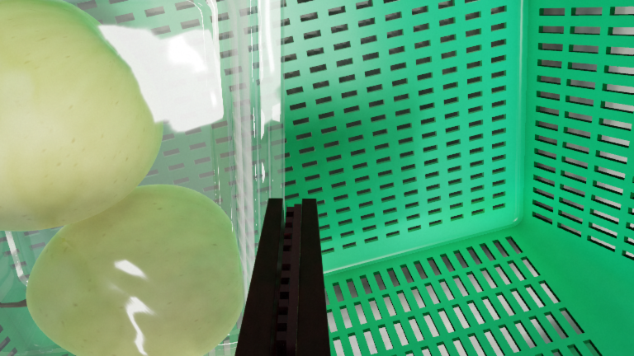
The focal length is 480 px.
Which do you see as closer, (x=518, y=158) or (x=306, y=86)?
(x=306, y=86)

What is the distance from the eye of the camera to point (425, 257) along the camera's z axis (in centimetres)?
24.6

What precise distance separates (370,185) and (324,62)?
0.064 metres

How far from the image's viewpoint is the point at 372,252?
0.248 m

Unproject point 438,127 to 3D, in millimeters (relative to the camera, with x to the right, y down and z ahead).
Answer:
(57, -24, 223)

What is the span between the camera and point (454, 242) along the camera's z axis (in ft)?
0.825

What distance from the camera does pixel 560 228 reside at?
0.231m

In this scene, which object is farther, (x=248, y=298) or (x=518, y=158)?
(x=518, y=158)

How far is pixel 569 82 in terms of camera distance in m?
0.200

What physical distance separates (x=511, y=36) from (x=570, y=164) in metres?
0.063

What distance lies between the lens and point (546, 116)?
21.5cm

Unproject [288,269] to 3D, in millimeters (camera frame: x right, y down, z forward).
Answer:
(-7, 21, 112)

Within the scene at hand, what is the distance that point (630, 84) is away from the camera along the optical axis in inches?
6.93

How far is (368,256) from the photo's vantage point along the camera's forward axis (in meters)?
0.248

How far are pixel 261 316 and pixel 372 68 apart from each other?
0.447 ft

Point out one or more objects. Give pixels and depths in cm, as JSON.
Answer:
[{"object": "green plastic bin", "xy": [603, 286], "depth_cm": 21.4}]

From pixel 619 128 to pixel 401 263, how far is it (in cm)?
11.4

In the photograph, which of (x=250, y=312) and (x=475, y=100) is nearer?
(x=250, y=312)
